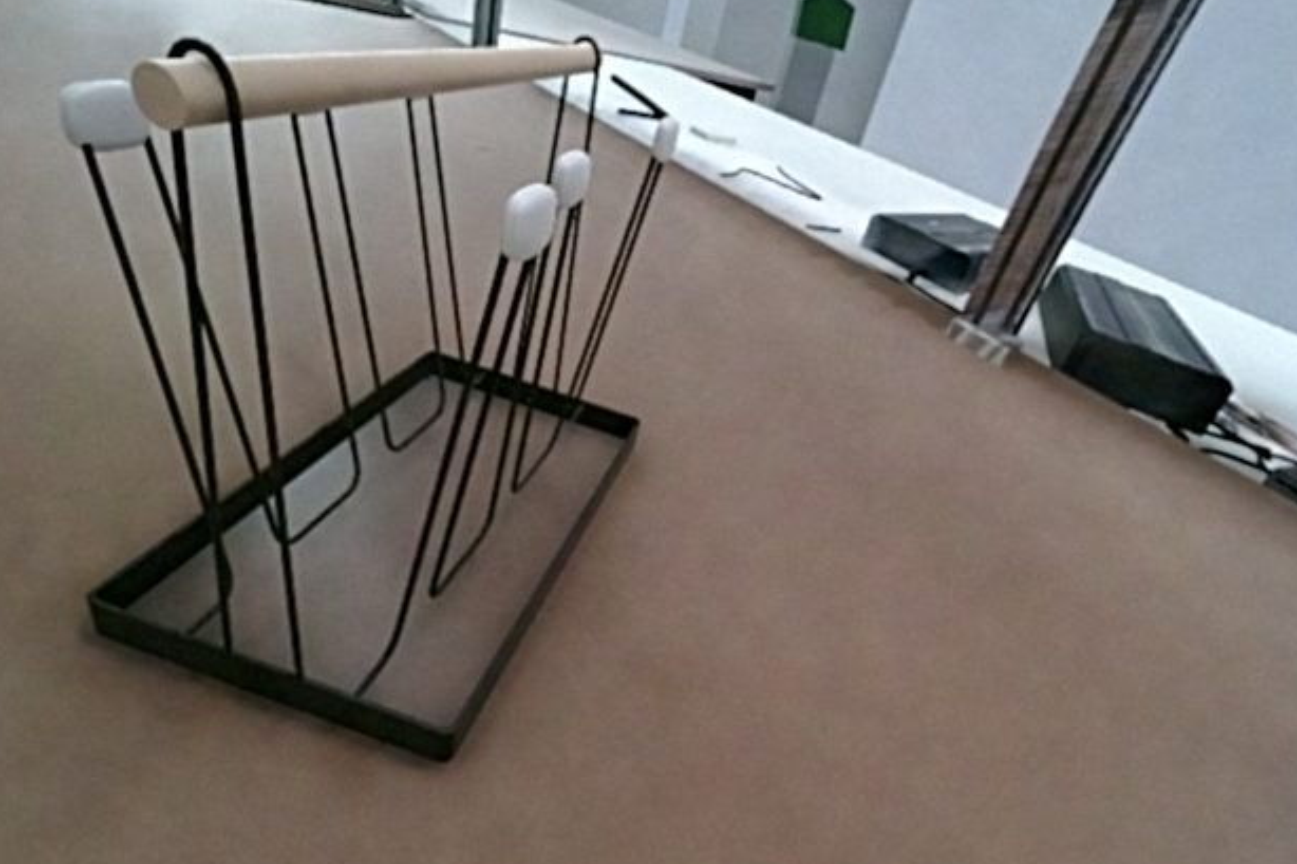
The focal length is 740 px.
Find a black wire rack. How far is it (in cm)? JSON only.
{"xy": [393, 552], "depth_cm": 30.4}
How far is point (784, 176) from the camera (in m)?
1.180
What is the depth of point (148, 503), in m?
0.297
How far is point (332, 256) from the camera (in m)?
0.531
